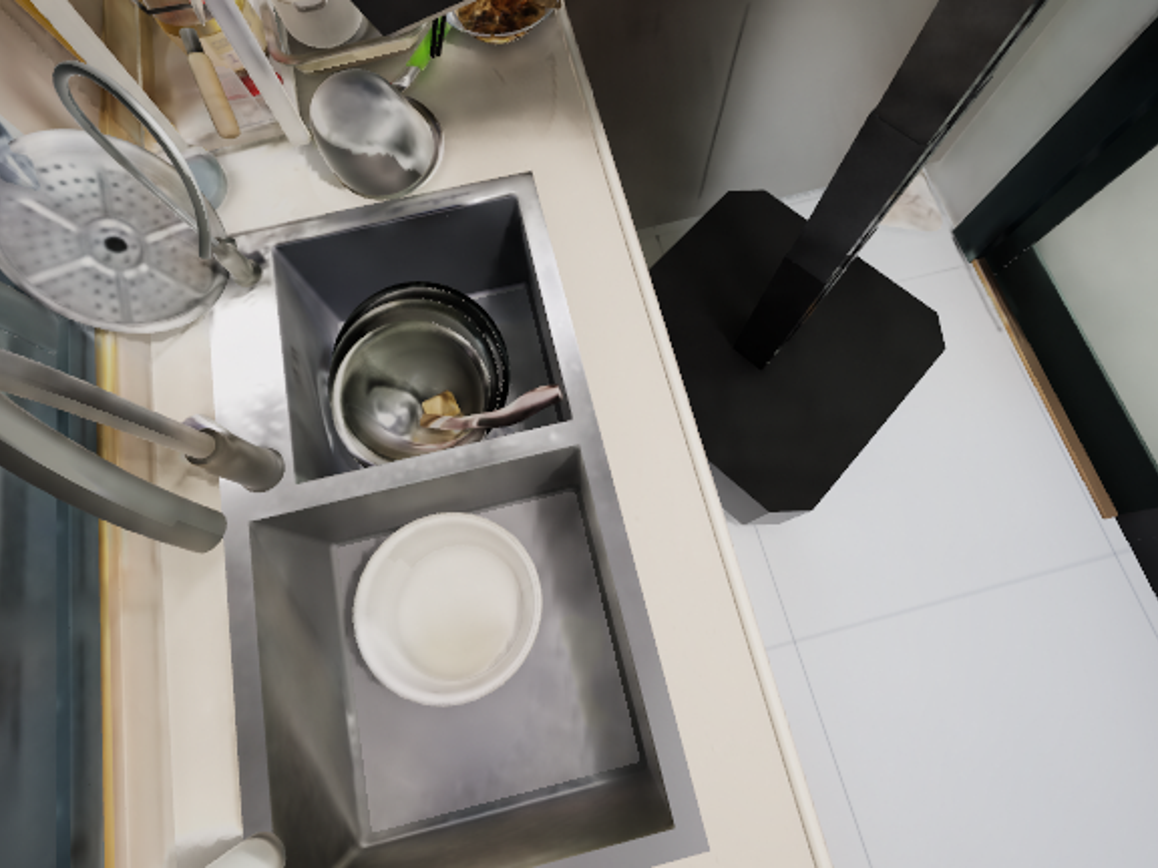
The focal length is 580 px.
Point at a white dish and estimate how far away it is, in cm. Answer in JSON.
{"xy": [415, 591], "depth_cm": 77.7}
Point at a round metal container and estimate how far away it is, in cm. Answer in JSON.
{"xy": [405, 308], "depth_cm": 74.8}
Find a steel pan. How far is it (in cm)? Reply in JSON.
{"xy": [374, 137], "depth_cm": 65.4}
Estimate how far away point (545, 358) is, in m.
0.878
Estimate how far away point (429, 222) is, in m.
0.733
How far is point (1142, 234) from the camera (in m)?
1.196
